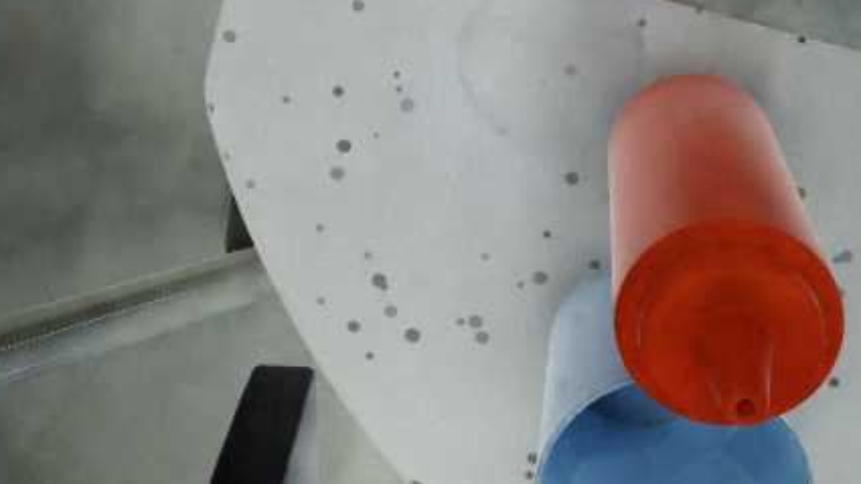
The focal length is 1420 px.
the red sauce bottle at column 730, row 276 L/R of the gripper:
right
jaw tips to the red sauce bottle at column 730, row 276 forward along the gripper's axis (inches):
1.8
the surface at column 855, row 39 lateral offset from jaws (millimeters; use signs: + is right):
+53
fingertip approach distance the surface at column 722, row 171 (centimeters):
7.5
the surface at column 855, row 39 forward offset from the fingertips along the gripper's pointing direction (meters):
0.138
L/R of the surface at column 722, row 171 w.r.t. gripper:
right
